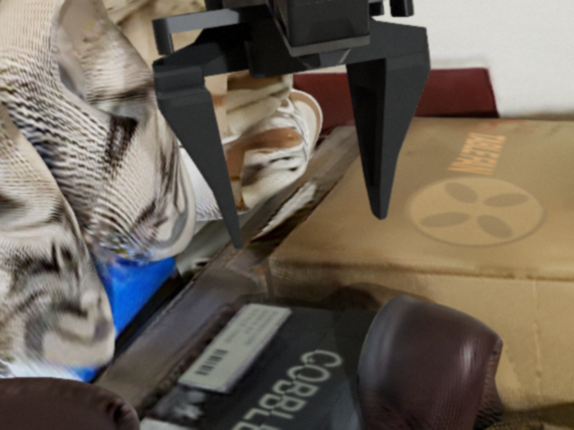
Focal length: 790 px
**Need depth of the dark brown shoes at column 418, row 372 from the camera.**
approximately 42.9cm

**how far point column 300, row 404 from the black shoe box at column 215, row 381**
approximately 6.8cm

**Is point column 471, row 324 less than 90cm out from the lens?**
yep

**Please report the distance between the lens and point column 298, row 155.**
approximately 67.4cm

**Which is at a greater distance from the camera, point column 135, row 278 or the black shoe box at column 215, row 381?**
point column 135, row 278

